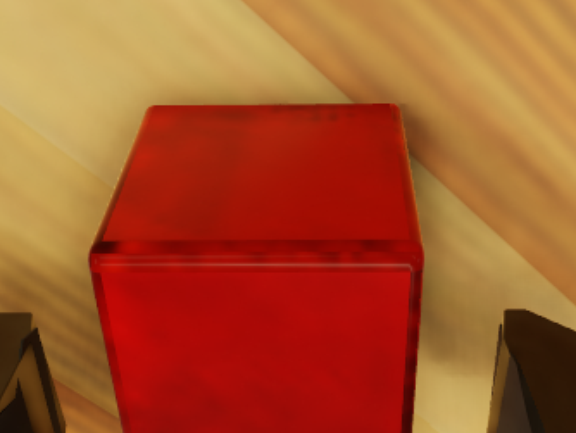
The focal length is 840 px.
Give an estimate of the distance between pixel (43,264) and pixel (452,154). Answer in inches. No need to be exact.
Best guess: 2 inches.
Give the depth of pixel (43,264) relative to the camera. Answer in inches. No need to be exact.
It's 4 inches away.
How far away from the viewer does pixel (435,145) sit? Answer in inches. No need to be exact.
Somewhere near 4 inches.
